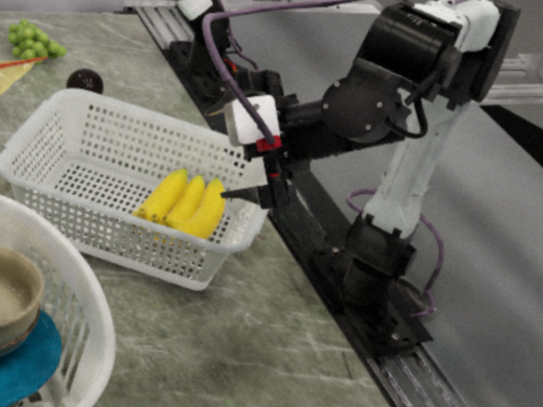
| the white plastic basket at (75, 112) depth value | 1.5 metres. |
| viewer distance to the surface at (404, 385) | 1.3 metres. |
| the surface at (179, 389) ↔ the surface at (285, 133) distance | 0.4 metres. |
